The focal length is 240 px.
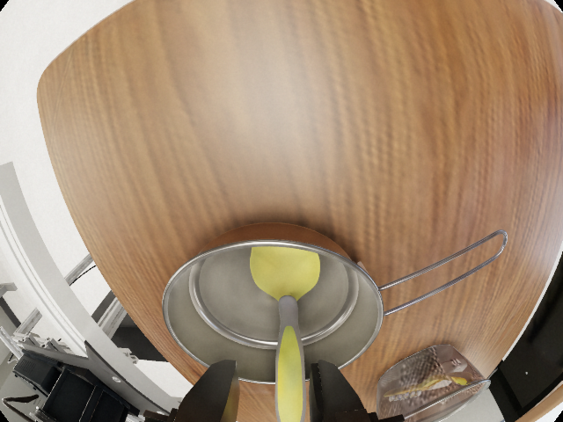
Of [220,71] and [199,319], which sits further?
[199,319]

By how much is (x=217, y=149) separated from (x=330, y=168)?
0.048m

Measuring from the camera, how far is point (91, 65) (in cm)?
7.5

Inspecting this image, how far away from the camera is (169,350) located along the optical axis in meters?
0.151

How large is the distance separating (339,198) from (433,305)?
11.1 cm

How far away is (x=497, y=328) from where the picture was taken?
0.519 feet

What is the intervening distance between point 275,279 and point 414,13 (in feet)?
0.470

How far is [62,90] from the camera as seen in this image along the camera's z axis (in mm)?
77

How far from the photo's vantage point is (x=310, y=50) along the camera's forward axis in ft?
0.257

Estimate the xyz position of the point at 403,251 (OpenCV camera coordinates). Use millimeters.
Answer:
(65, 21, 114)

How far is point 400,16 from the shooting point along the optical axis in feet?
0.227

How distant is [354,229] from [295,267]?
3.3cm

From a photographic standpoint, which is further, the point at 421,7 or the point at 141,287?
the point at 141,287

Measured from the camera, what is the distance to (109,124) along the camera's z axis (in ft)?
0.287

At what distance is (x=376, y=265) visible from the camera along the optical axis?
4.60 inches

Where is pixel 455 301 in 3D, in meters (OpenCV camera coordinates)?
(0.127, 0.067, 0.133)

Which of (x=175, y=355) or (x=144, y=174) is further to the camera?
(x=175, y=355)
